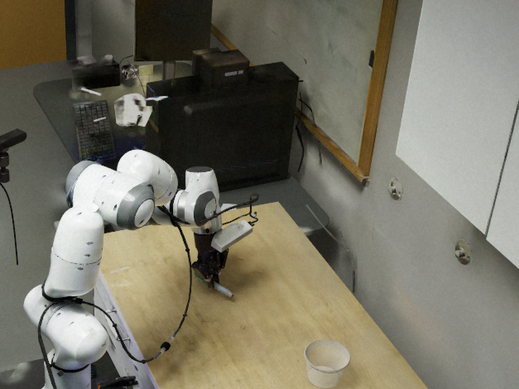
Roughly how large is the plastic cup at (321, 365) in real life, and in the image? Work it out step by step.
Real size ~ 12.4 cm
Opposite edges: (312, 383), (335, 341)
Size in pixels = sqrt((335 - 312)**2 + (383 - 341)**2) = 48 px
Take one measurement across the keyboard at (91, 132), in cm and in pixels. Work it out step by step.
Real size ~ 13.5 cm
Opposite edges: (77, 135), (111, 130)
Size in pixels = sqrt((111 - 77)**2 + (135 - 130)**2) = 34 px
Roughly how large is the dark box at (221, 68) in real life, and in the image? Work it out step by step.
Real size ~ 16.7 cm
Opposite edges: (200, 72), (249, 65)
Size in pixels = sqrt((249 - 200)**2 + (72 - 65)**2) = 49 px
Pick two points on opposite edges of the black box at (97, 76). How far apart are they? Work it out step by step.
Real size ~ 20.3 cm
Opposite edges: (72, 80), (119, 74)
Size in pixels = sqrt((119 - 72)**2 + (80 - 74)**2) = 47 px
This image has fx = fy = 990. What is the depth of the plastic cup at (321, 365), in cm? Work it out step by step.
Distance = focal length * real size / size in pixels = 990 * 12.4 / 48 = 255.8 cm
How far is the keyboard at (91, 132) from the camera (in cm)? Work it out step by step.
Distance = focal length * real size / size in pixels = 990 * 13.5 / 34 = 393.1 cm
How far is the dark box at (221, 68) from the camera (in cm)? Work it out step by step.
Distance = focal length * real size / size in pixels = 990 * 16.7 / 49 = 337.4 cm
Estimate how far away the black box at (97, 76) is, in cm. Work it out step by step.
Distance = focal length * real size / size in pixels = 990 * 20.3 / 47 = 427.6 cm
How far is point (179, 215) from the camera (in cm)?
255.0
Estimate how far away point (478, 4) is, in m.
2.116
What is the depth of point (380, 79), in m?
3.072
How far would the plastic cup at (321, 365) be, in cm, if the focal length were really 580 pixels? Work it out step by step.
Distance = focal length * real size / size in pixels = 580 * 12.4 / 48 = 149.8 cm
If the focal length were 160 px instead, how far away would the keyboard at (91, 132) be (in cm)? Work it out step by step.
Distance = focal length * real size / size in pixels = 160 * 13.5 / 34 = 63.5 cm
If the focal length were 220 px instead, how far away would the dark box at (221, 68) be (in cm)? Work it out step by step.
Distance = focal length * real size / size in pixels = 220 * 16.7 / 49 = 75.0 cm
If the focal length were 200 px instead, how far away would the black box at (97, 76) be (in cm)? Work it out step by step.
Distance = focal length * real size / size in pixels = 200 * 20.3 / 47 = 86.4 cm
